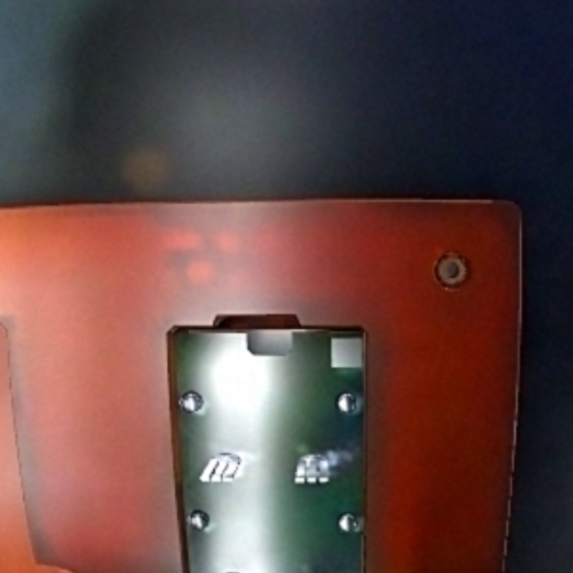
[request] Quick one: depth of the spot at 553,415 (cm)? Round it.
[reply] Close to 16 centimeters.
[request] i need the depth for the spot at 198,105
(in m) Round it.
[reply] Looks like 0.16 meters.
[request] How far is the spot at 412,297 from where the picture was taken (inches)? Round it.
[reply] The depth is 5 inches.
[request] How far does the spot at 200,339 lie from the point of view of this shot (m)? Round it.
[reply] It's 0.14 meters away.
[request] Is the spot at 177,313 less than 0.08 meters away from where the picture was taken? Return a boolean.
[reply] false
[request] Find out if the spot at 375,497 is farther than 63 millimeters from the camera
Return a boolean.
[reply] true
